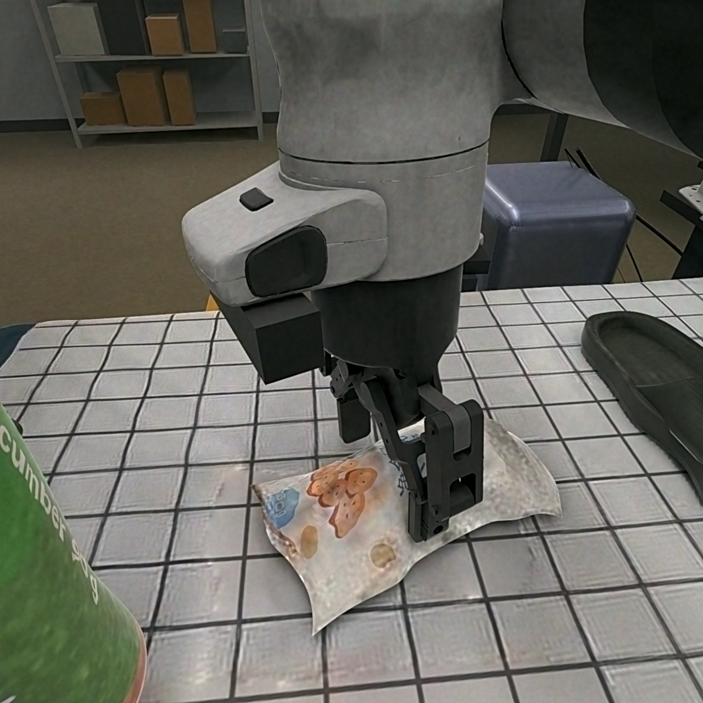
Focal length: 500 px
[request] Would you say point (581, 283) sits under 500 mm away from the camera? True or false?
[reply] false
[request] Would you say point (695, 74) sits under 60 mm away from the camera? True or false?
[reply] false
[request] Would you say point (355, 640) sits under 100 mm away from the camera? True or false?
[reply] false
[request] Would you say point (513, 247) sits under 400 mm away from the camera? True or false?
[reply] false
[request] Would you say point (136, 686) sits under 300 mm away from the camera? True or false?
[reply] true
